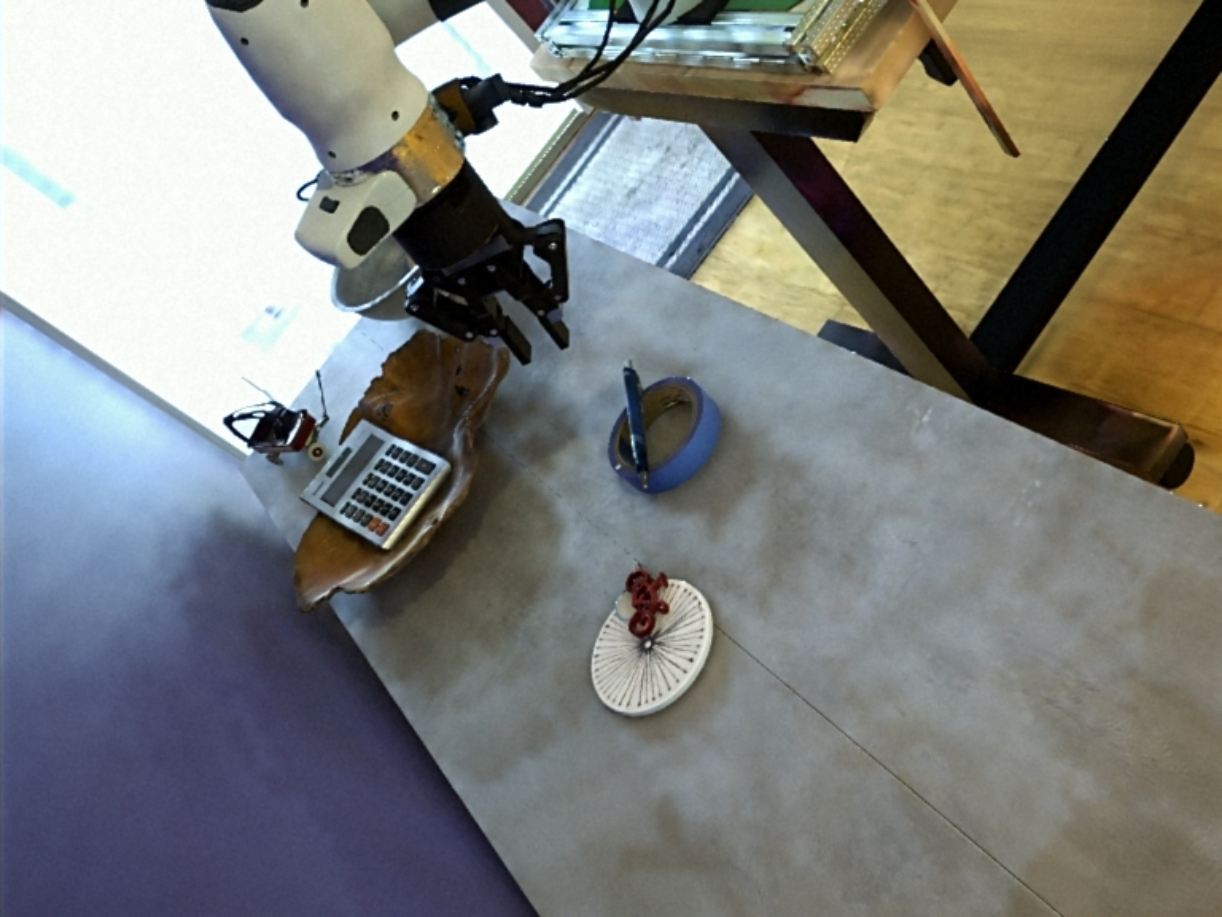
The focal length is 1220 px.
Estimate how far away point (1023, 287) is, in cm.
170.5
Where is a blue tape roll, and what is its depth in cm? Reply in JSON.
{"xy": [707, 408], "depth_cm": 94.9}
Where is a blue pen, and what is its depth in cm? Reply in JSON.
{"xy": [632, 405], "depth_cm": 98.6}
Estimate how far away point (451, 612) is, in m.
1.054
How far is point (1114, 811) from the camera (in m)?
0.615
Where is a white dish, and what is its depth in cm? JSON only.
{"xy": [634, 678], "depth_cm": 86.3}
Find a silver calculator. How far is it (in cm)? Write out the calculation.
Position in the image: (365, 489)
Edge pixels: (343, 526), (408, 441)
Size in the image = √((408 − 343)² + (526 − 441)²) = 107 px
Actual size ≈ 10.2 cm
Distance = focal length × actual size / size in the image = 1220 × 10.2 / 107 = 116.3 cm
